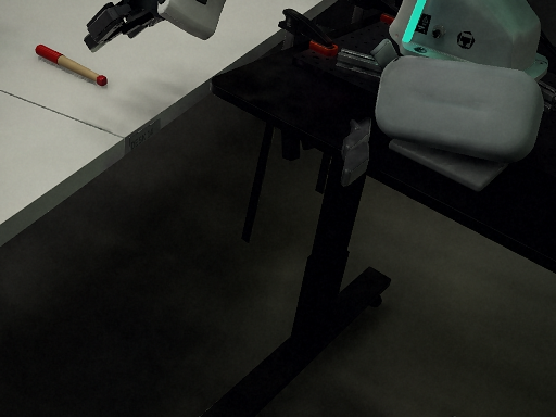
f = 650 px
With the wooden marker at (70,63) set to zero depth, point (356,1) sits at 20.8 centimetres.
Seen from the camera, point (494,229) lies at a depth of 68.3 centimetres.
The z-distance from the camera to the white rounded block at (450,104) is 72.7 centimetres.
